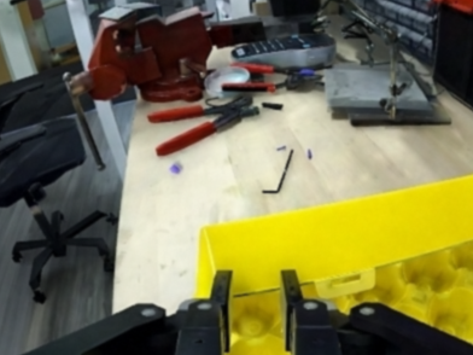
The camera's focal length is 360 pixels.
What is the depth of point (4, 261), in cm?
155.1
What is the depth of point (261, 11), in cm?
100.5
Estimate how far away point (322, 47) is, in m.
0.630
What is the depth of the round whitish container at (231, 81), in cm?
64.0
